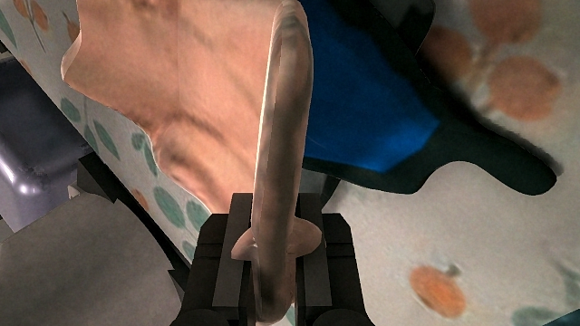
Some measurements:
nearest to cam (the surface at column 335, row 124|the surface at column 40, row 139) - the surface at column 335, row 124
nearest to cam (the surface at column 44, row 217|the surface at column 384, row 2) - the surface at column 384, row 2
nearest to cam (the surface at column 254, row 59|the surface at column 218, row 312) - the surface at column 218, row 312
